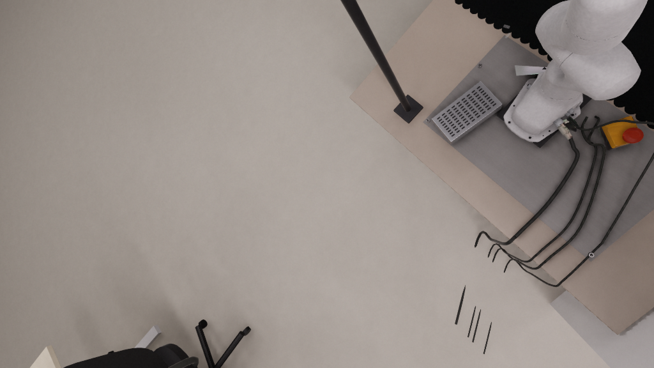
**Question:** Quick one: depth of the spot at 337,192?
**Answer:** 208.2 cm

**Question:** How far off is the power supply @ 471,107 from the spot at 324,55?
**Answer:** 131.4 cm

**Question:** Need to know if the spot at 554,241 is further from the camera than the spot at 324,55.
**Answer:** Nope

